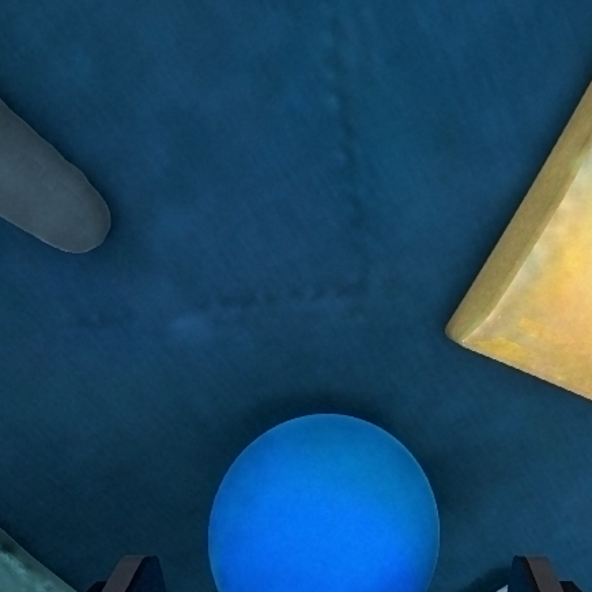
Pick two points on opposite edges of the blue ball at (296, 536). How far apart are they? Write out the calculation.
Actual size ≈ 5.8 cm
Endpoints: (208, 536), (439, 536)
Size in pixels = 439 - 208 = 231 px
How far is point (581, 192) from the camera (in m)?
0.104
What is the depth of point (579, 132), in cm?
10.9
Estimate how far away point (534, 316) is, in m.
0.114
